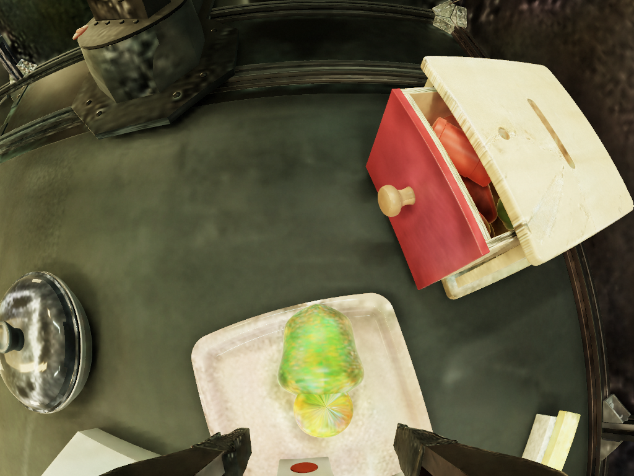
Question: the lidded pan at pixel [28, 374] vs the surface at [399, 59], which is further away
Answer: the surface at [399, 59]

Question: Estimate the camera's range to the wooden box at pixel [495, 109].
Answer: 152 millimetres

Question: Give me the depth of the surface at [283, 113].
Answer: 278 millimetres

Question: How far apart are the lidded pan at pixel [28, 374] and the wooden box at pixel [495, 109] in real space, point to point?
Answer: 373 millimetres

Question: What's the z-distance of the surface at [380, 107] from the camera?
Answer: 289 millimetres

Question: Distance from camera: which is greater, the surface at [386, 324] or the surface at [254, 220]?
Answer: the surface at [254, 220]

